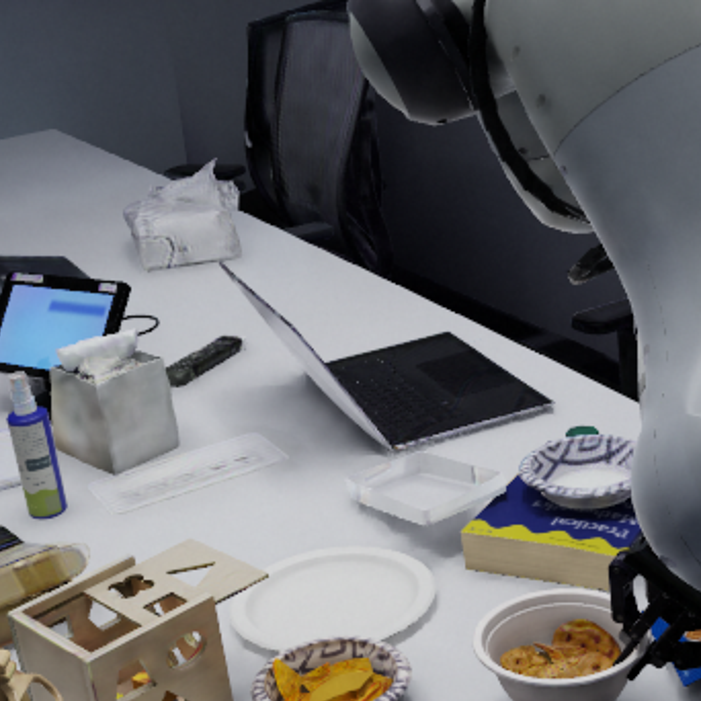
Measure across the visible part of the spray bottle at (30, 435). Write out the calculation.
Actual size ≈ 19.5 cm
Edges: (16, 371), (50, 518)
Apparent size = √((50 − 16)² + (518 − 371)²) = 151 px
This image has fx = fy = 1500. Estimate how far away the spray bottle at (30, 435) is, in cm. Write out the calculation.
Depth = focal length × actual size / apparent size = 1500 × 19.5 / 151 = 193.7 cm
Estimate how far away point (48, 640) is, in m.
1.345
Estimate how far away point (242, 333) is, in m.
2.478
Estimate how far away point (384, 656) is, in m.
1.447
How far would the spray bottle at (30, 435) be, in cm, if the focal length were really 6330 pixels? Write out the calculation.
Depth = focal length × actual size / apparent size = 6330 × 19.5 / 151 = 817.5 cm
